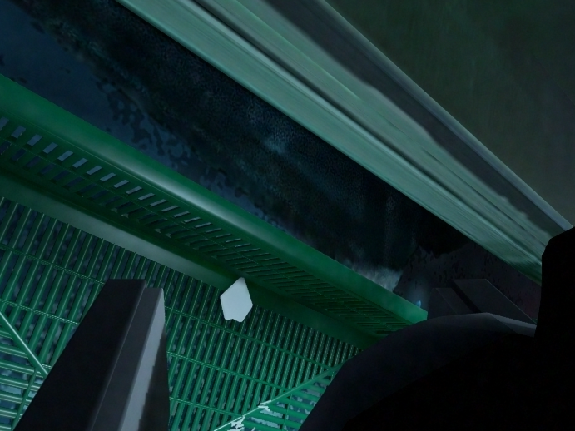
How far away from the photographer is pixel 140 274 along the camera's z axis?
26.3cm

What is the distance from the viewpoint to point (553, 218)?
28.2cm

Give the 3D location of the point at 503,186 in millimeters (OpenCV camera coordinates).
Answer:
(105, -14, 253)

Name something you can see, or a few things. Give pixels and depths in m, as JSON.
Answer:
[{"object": "white scrap", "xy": [231, 308], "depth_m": 0.301}]

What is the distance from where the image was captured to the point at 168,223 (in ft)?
0.806

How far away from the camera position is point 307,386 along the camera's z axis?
1.131 ft

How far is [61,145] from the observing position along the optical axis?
18.6cm

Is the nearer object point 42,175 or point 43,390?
point 43,390

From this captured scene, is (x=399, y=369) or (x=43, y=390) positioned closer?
(x=399, y=369)

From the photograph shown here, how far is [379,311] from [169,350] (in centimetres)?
13.7

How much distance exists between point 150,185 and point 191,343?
116 mm

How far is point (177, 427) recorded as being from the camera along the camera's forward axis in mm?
274

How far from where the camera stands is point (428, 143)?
224 mm

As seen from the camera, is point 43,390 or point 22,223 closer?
point 43,390

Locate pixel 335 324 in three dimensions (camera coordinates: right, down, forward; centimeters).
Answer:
(3.5, 8.0, 36.7)

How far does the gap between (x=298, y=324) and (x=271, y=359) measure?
0.031 m

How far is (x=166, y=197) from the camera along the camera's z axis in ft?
0.706

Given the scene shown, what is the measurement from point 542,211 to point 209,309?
7.52 inches
